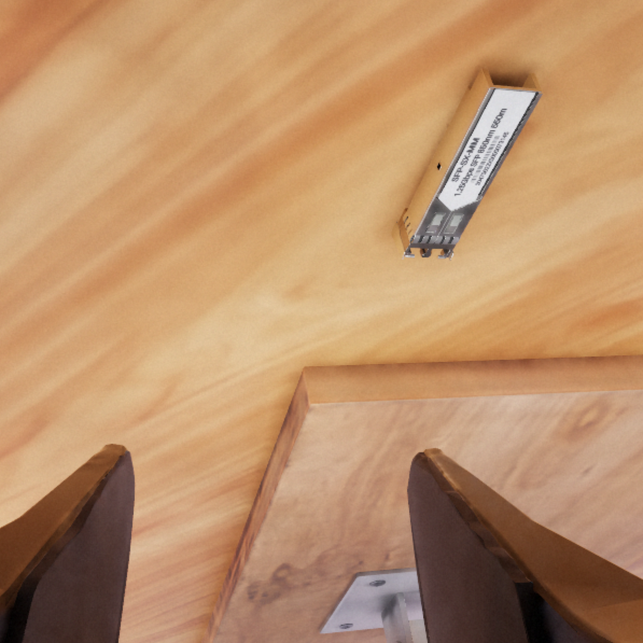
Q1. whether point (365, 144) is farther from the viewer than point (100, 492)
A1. yes

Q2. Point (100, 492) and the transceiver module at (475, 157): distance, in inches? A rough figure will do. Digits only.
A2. 5

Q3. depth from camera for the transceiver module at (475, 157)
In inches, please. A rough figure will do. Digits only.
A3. 9

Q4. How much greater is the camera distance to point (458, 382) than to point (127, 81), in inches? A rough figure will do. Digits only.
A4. 5

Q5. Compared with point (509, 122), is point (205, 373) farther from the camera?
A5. yes

